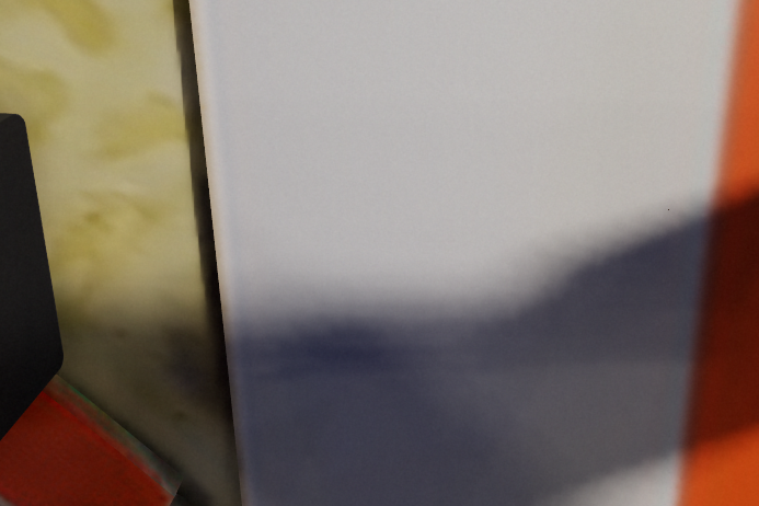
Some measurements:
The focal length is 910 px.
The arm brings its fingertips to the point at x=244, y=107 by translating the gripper 2cm left, 1cm up and 1cm forward.
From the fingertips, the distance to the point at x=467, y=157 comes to 1cm.
